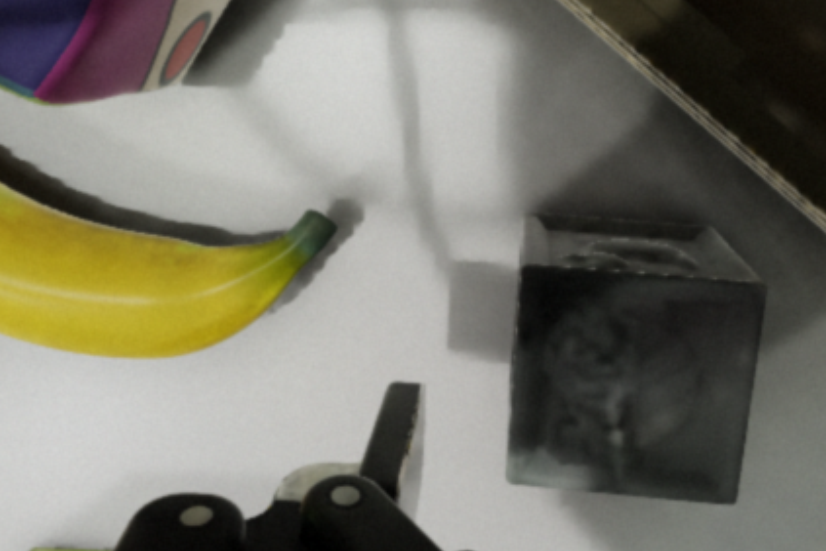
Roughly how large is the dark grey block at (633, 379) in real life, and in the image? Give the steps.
Actual size ≈ 7.4 cm
Opposite edges: (624, 493), (647, 220)
Size in pixels = √((647 - 624)² + (493 - 220)²) = 274 px
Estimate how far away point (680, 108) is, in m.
0.22
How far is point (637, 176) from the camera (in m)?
0.23
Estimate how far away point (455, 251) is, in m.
0.23
